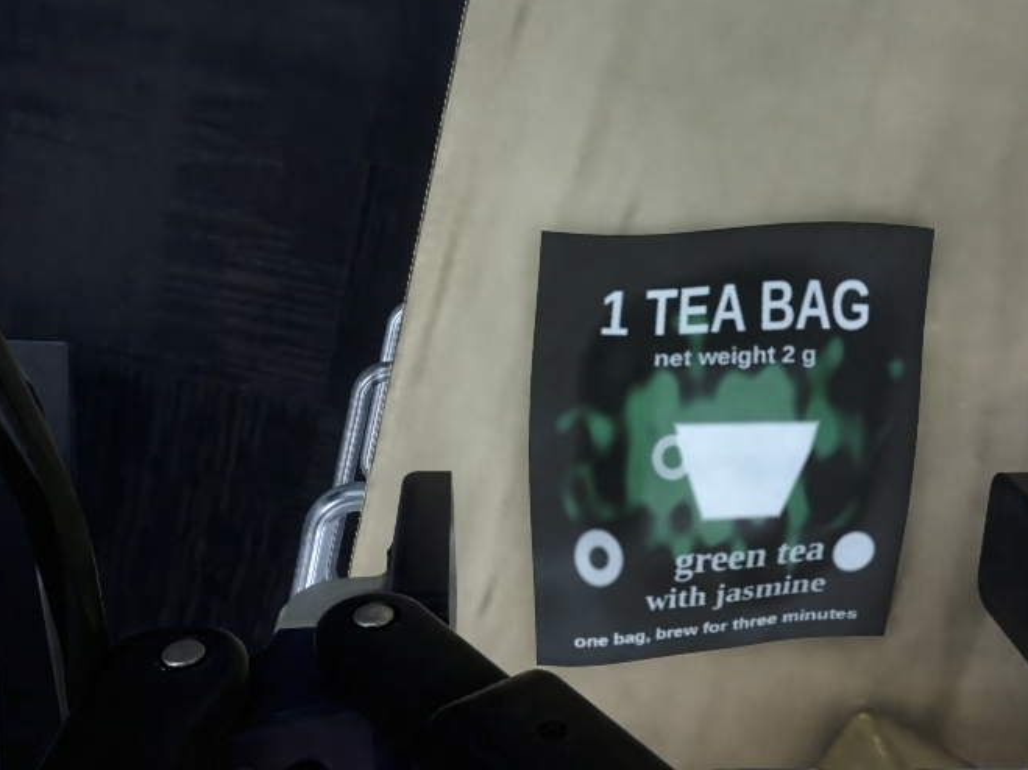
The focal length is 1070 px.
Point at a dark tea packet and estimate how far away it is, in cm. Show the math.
Location: (744, 462)
Edges: (731, 227), (731, 648)
Size in pixels = 648 - 227 = 421 px
Actual size ~ 7.3 cm
Depth = focal length * actual size / size in pixels = 1070 * 7.3 / 421 = 18.6 cm
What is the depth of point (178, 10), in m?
1.004
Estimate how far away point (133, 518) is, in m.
1.102
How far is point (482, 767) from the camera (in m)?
0.085
